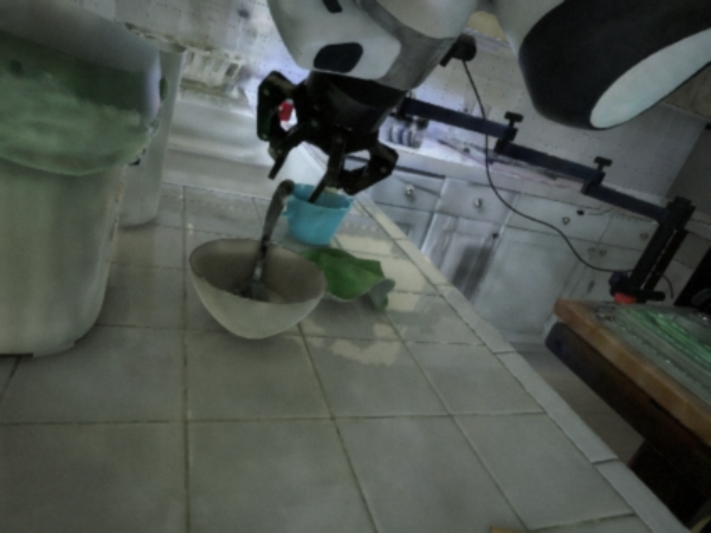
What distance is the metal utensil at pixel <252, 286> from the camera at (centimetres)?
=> approximately 47.3cm
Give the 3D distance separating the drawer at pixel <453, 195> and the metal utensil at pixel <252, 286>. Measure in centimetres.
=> approximately 152.9cm
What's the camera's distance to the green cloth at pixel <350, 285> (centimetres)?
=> approximately 53.2cm
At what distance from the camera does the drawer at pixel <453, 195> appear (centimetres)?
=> approximately 188.8cm
